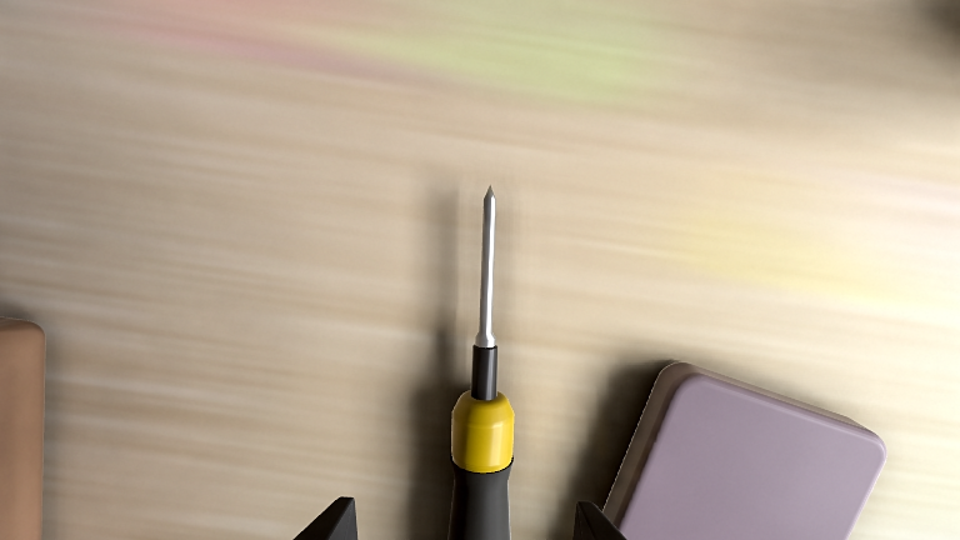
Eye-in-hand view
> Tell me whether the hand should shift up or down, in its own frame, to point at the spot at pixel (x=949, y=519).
Down
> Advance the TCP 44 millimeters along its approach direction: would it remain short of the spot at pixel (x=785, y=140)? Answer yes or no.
Yes
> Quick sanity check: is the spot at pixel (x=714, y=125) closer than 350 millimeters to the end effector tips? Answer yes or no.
Yes
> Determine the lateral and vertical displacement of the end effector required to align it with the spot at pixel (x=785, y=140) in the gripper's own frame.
104 millimeters to the right and 66 millimeters up
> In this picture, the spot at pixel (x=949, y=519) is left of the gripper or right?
Right
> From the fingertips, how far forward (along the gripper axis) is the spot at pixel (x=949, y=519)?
69 millimeters
